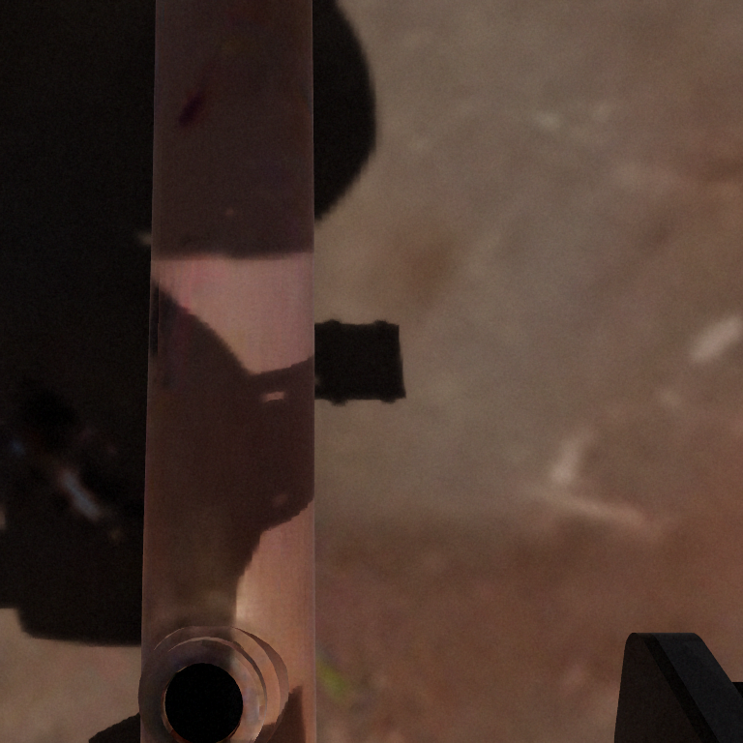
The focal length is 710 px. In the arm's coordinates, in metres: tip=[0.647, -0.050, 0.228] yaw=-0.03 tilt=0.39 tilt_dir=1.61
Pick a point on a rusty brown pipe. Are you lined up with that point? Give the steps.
Rusty brown pipe: at (253, 252)
Where the gripper would land: (347, 529)
Gap right in the image ≈ -0.018 m
Gap up in the image ≈ 0.074 m
Image right, in the arm's axes = (cos(yaw), sin(yaw)) = (cos(-0.03), sin(-0.03)) = (1.000, -0.030)
Image up, in the arm's axes = (-sin(yaw), cos(yaw)) = (0.030, 1.000)
Move = gap right * image right + gap up * image up = -0.018 * (1.000, -0.030) + 0.074 * (0.030, 1.000) = (-0.016, 0.075) m
Goal = tip + move = (0.647, -0.050) + (-0.016, 0.075) = (0.631, 0.025) m
Length of the move = sqrt((-0.016)^2 + 0.075^2) = 0.077 m
Lined up (within 0.02 m)? 0.077 >= 0.02, so no
